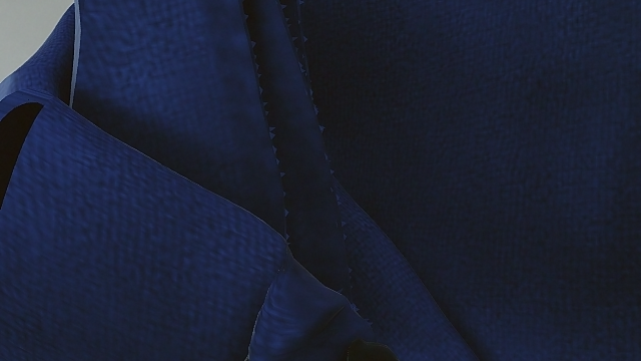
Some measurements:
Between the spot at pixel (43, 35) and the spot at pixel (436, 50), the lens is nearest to the spot at pixel (436, 50).
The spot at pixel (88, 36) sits 0.12 m from the camera.
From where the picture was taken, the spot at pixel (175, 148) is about 0.13 m away.
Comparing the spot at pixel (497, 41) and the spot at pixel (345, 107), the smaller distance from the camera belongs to the spot at pixel (497, 41).
